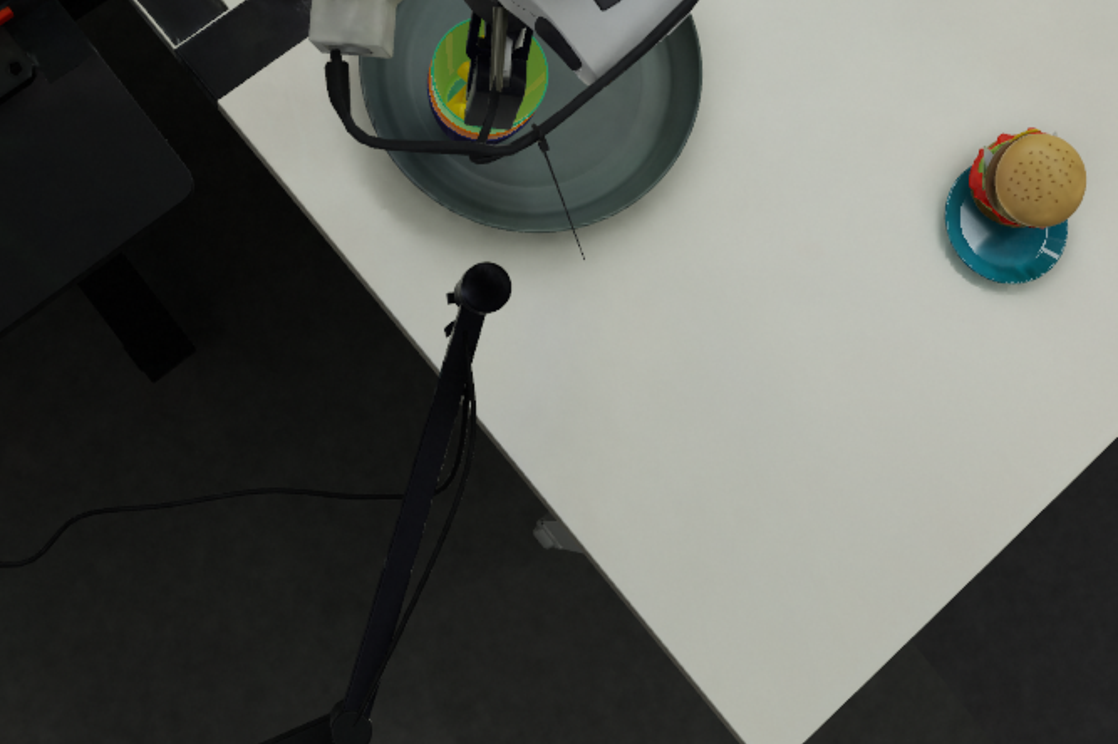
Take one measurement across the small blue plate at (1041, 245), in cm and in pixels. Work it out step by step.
Real span ≈ 9.3 cm
Edges: (945, 204), (1054, 264)
Span in the image = √((1054 − 945)² + (264 − 204)²) = 124 px
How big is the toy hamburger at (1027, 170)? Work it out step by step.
Real span ≈ 7.1 cm
Edges: (1027, 127), (1027, 225)
Span in the image = 225 − 127 = 98 px
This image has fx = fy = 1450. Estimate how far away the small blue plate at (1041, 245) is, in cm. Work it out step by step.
Distance from the camera = focal length × real span ÷ span in the image = 1450 × 9.3 ÷ 124 = 108.8 cm
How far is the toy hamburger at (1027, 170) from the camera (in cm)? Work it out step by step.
Distance from the camera = focal length × real span ÷ span in the image = 1450 × 7.1 ÷ 98 = 105.1 cm
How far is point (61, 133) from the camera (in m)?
1.081
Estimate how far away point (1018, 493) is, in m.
1.058
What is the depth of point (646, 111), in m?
1.082
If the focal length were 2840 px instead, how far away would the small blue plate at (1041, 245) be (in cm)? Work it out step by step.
Distance from the camera = focal length × real span ÷ span in the image = 2840 × 9.3 ÷ 124 = 213.0 cm
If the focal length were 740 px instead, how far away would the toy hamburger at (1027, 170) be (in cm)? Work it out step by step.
Distance from the camera = focal length × real span ÷ span in the image = 740 × 7.1 ÷ 98 = 53.6 cm
